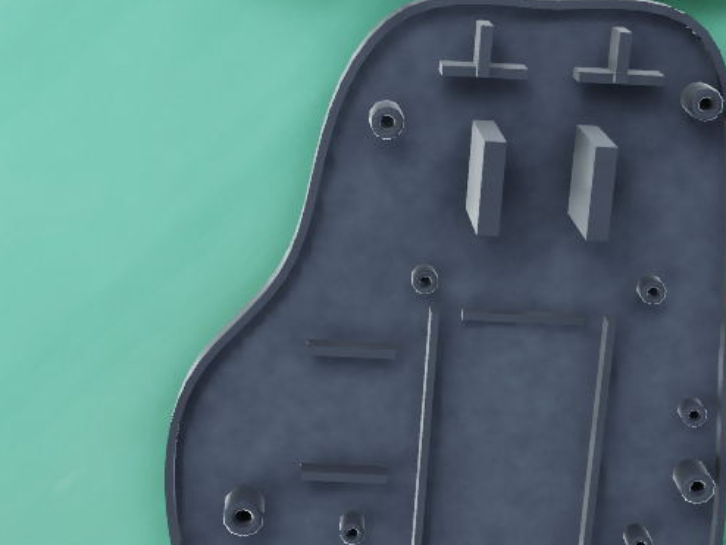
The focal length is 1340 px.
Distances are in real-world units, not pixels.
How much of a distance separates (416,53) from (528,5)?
0.046 ft

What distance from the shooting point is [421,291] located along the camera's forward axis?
0.542ft

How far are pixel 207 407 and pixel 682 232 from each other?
0.063 meters

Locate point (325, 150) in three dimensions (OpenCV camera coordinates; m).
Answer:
(-0.004, -0.015, 0.160)

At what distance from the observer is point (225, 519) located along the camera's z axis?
172mm

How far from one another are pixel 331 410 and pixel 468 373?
0.71 inches

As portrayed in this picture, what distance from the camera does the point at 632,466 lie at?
0.176m

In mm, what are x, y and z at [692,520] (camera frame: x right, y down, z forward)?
(43, 32, 179)

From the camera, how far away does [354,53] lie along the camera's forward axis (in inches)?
6.23

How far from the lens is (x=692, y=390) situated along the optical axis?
17.3 centimetres

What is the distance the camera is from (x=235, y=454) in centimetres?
17.4

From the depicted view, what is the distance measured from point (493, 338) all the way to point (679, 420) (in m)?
0.027

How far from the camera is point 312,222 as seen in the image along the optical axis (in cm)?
16.4

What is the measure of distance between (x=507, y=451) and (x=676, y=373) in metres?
0.024

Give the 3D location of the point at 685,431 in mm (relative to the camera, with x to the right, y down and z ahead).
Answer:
(41, 20, 175)

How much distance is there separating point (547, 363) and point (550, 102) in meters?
0.034

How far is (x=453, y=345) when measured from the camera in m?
0.170

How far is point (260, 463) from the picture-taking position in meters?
0.174
